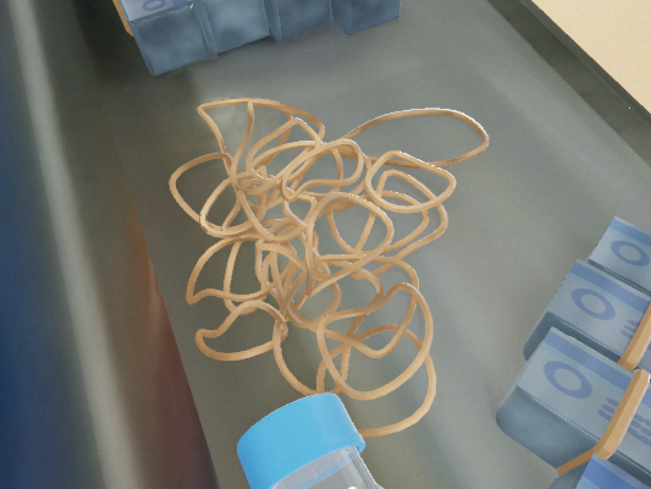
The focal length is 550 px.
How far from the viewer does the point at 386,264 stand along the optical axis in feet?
0.534

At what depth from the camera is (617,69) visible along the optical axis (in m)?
0.375

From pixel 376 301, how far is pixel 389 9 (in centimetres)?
13.2

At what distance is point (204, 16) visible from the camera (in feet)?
0.699

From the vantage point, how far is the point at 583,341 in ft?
0.412

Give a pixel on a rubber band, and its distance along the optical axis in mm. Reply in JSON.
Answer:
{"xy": [463, 115], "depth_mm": 199}

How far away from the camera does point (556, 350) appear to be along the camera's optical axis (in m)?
0.122

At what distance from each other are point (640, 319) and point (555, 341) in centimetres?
2.2

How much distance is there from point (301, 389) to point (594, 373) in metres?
0.071

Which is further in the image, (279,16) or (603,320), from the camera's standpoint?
(279,16)

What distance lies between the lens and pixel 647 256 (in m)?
0.135

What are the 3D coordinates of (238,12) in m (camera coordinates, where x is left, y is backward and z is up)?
(0.034, -0.216, 0.091)

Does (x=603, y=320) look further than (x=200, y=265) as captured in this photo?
No

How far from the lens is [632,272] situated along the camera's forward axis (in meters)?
0.133

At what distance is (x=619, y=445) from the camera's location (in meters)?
0.110

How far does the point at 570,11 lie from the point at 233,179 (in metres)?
0.354

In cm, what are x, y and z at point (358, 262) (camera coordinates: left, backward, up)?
(-0.9, -15.5, -0.5)

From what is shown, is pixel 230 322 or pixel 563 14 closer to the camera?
pixel 230 322
